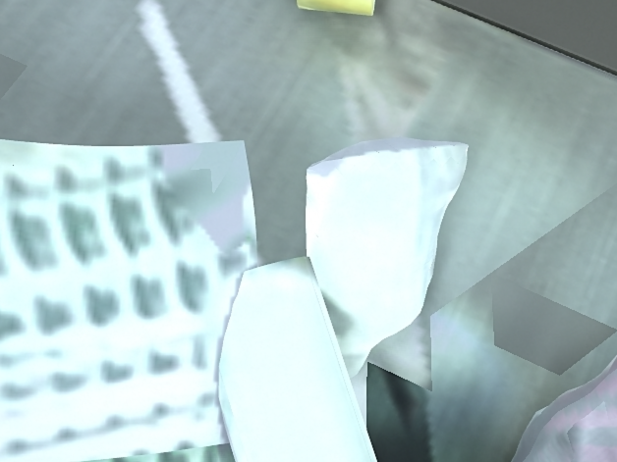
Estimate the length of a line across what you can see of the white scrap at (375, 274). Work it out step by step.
True size: about 11.4 cm
Edges: (368, 355), (389, 138)
Size in the image = sqrt((389 - 368)^2 + (355 - 138)^2) = 218 px
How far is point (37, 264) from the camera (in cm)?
39.8
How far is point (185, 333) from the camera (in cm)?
42.4
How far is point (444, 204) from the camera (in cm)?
48.6
